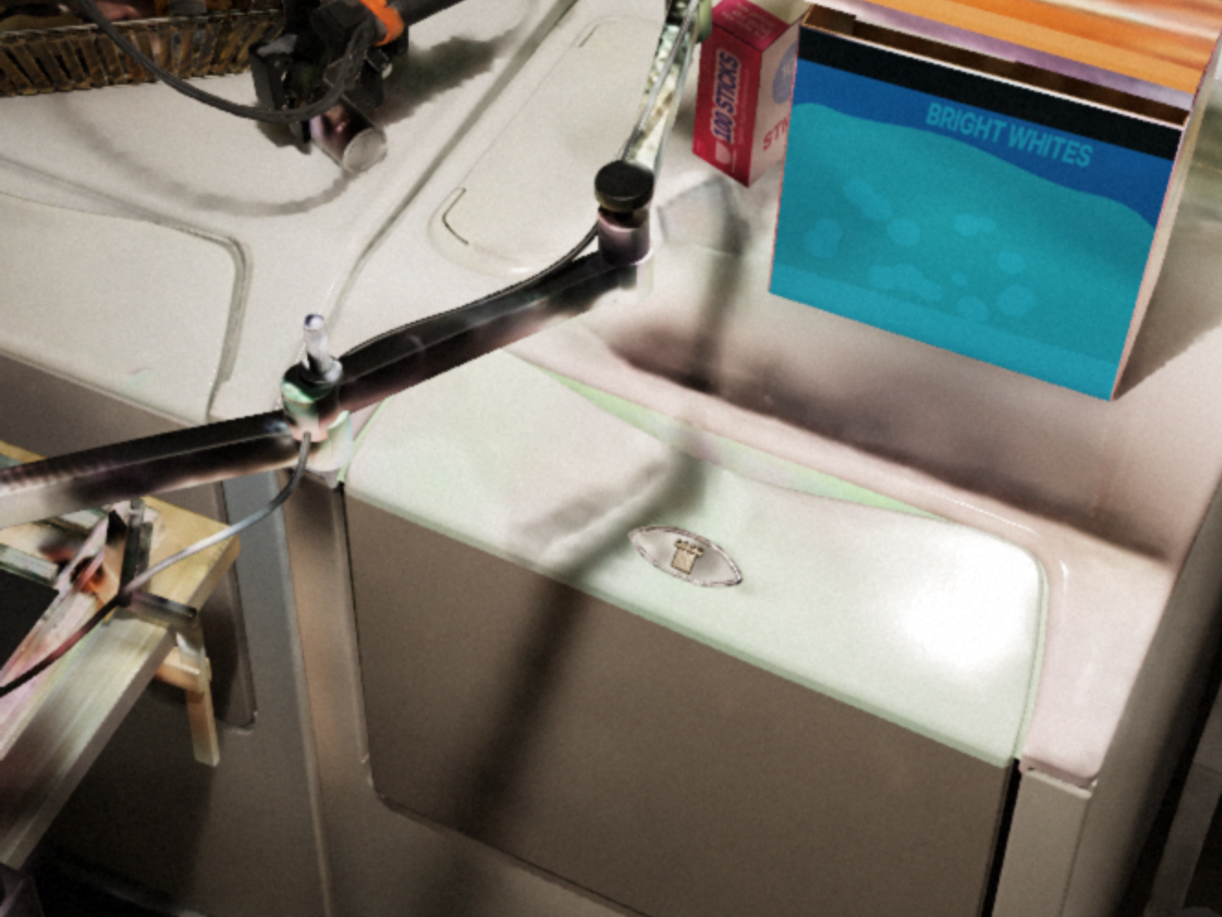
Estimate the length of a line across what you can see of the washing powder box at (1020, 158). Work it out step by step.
Physical size ≈ 28.6 cm
Edge pixels: (791, 95), (1179, 202)
Size in pixels = √((1179 - 791)² + (202 - 95)²) = 402 px
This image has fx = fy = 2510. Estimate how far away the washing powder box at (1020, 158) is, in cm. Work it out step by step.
Depth = focal length × physical size / size in pixels = 2510 × 28.6 / 402 = 178.6 cm
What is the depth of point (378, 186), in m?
2.030
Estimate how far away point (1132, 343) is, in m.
1.918
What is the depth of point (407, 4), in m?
1.880
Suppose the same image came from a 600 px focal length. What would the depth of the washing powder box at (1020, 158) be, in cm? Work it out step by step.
Depth = focal length × physical size / size in pixels = 600 × 28.6 / 402 = 42.7 cm
